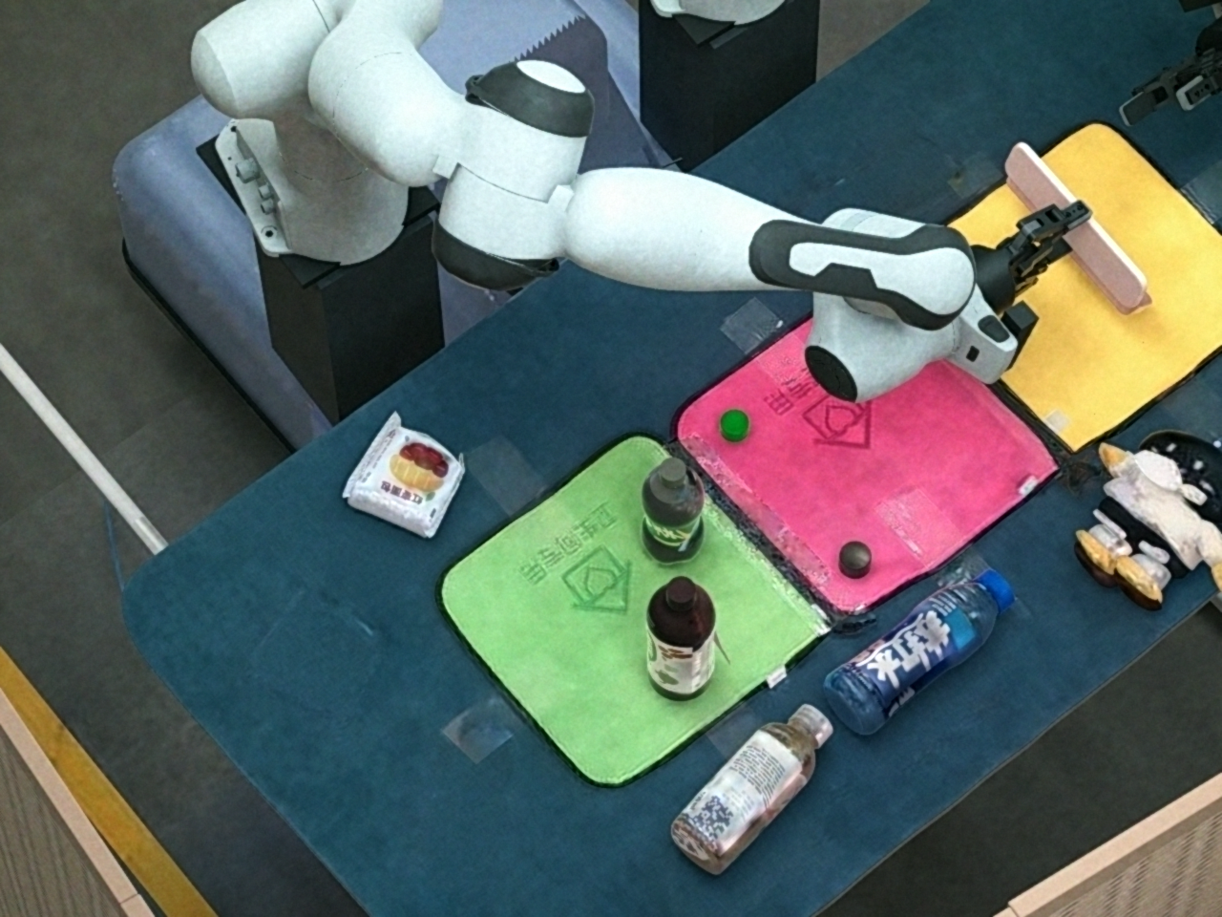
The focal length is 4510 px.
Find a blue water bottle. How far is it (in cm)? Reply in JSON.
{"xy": [950, 615], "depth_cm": 437.9}
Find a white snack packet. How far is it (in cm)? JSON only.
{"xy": [403, 481], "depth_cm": 450.3}
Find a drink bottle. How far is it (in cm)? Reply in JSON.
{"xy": [763, 793], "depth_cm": 430.3}
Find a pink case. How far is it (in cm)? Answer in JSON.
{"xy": [1091, 237], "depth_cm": 450.6}
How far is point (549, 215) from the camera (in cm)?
413.5
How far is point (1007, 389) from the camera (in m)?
4.570
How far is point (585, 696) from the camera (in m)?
4.419
